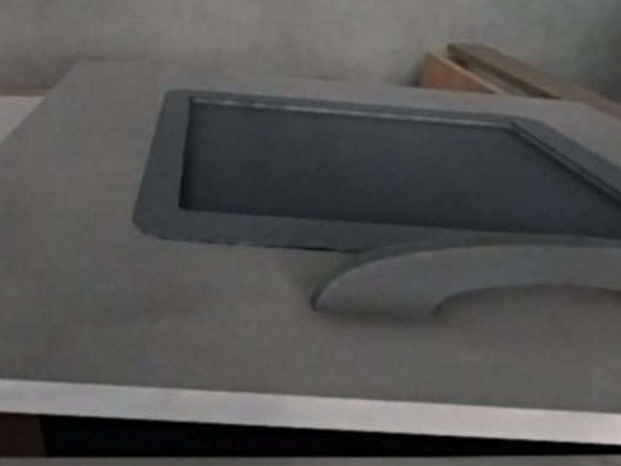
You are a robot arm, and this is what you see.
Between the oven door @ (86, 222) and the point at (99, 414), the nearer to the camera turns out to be the point at (99, 414).
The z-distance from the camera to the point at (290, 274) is 16.6 centimetres.
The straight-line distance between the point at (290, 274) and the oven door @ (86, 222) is 6.5 centimetres.
